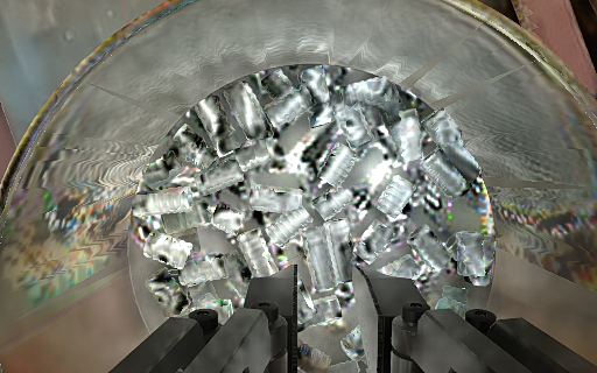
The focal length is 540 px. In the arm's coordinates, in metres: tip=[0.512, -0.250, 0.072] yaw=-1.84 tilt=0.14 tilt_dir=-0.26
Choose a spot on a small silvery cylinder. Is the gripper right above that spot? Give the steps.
Small silvery cylinder: pixel (320, 247)
Going straight down, the gripper lands at: (323, 266)
Offset right in the picture: about -0.002 m
Offset up in the picture: about 0.007 m
Picture right, in the arm's axes = (cos(yaw), sin(yaw)) = (cos(-1.84), sin(-1.84)) = (-0.266, -0.964)
Picture up, in the arm's axes = (-sin(yaw), cos(yaw)) = (0.964, -0.266)
Move = offset right * picture right + offset up * picture up = -0.002 * (-0.266, -0.964) + 0.007 * (0.964, -0.266) = (0.007, 0.000) m
Goal = tip + move = (0.512, -0.250) + (0.007, 0.000) = (0.519, -0.250) m
Distance to move = sqrt(0.007^2 + 0.000^2) = 0.007 m
Lined up (within 0.02 m)? 0.007 < 0.02, so yes
